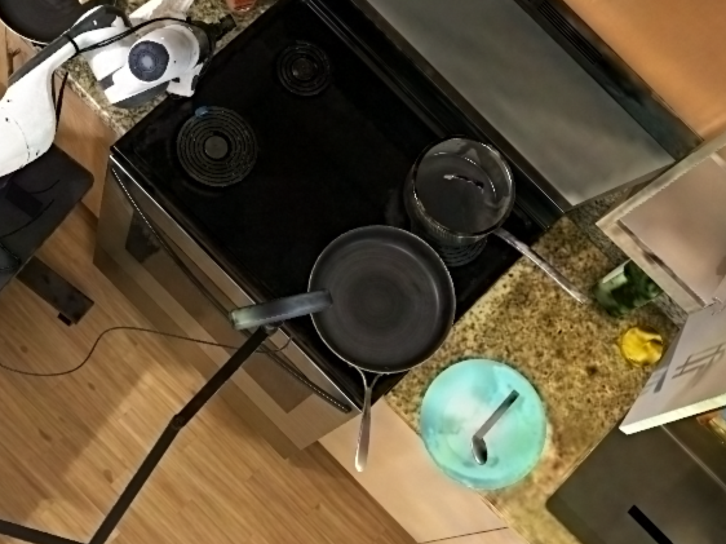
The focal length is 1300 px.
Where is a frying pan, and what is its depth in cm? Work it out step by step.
Position in the image: (406, 304)
Endpoints: (337, 355), (453, 322)
Span in pixels = √((453 − 337)² + (355 − 322)²) = 121 px
Actual span ≈ 25.5 cm
Depth = focal length × actual span ÷ span in pixels = 1300 × 25.5 ÷ 121 = 274.0 cm
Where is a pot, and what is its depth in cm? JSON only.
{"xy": [408, 197], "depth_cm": 271.4}
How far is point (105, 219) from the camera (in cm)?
312.8
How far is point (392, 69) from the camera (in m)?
2.814
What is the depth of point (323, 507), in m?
3.593
